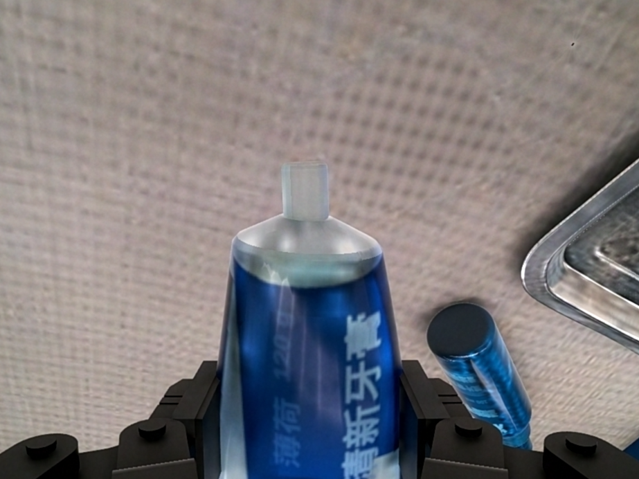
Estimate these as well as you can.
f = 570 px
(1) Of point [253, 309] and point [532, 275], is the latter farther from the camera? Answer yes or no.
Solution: yes
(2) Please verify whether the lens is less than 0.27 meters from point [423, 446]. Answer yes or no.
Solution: yes
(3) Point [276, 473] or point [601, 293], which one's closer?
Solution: point [276, 473]
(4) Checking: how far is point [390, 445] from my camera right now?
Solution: 0.136 meters
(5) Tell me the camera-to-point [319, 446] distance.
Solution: 0.128 meters
